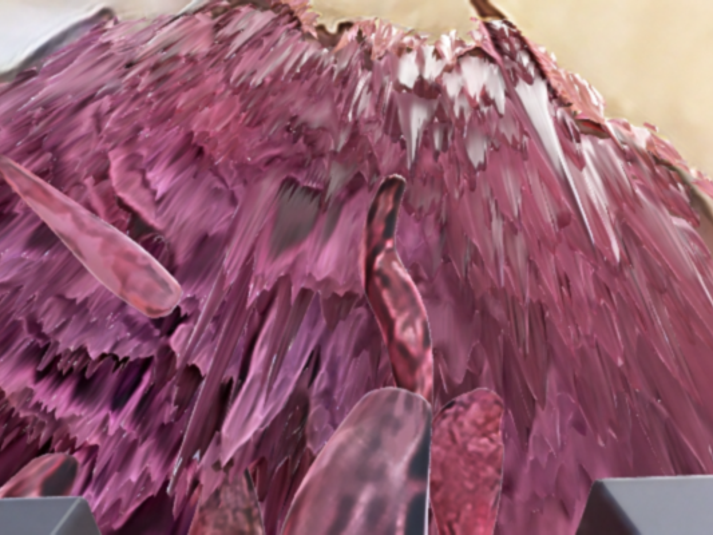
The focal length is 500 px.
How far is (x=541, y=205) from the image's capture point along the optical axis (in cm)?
26.4

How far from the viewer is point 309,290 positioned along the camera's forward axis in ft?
0.877

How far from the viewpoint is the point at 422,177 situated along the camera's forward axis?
11.23 inches

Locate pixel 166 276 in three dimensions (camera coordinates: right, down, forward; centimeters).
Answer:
(-7.2, 0.3, 19.0)

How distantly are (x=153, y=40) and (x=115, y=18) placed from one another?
5.1 centimetres

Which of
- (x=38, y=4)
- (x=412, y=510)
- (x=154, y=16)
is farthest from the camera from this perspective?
(x=154, y=16)

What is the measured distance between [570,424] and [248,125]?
0.796ft

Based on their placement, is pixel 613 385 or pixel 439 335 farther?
pixel 439 335

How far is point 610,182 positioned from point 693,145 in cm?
6.2

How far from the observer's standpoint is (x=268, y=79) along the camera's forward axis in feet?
1.068

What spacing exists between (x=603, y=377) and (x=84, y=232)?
9.54 inches

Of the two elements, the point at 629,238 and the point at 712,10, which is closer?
the point at 712,10

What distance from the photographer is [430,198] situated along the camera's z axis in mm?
292

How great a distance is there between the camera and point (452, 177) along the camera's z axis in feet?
0.953

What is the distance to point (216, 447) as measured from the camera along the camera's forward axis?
22.2cm

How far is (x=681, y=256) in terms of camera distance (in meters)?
0.236

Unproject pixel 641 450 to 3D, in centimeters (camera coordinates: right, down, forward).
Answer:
(14.2, 9.1, 24.7)
